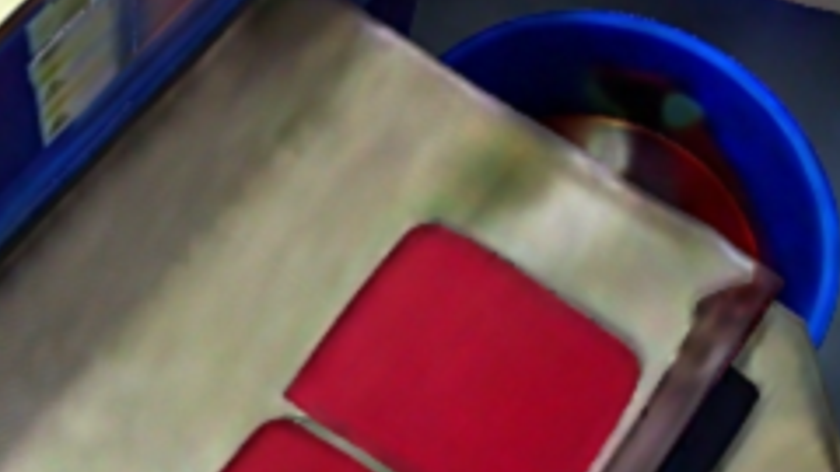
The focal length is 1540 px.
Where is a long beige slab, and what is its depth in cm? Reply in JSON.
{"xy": [442, 410], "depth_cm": 119.4}
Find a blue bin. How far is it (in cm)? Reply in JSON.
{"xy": [680, 106], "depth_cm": 188.9}
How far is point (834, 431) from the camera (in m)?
1.219
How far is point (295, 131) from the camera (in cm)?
129.4
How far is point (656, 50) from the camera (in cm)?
183.6
